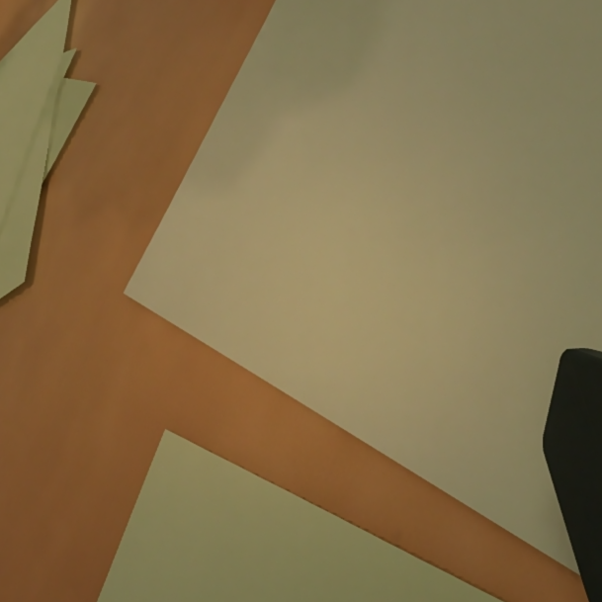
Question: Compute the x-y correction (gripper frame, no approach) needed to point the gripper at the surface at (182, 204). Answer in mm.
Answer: 39 mm left and 42 mm down

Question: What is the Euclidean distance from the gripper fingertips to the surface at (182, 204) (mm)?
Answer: 219 mm

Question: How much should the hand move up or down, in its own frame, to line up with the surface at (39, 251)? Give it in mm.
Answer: 92 mm down

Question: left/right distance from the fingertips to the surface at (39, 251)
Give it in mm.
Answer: 138 mm left

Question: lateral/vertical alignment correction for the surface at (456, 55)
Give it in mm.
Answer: 65 mm right and 25 mm up

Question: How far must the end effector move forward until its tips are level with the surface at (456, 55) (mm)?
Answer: 161 mm

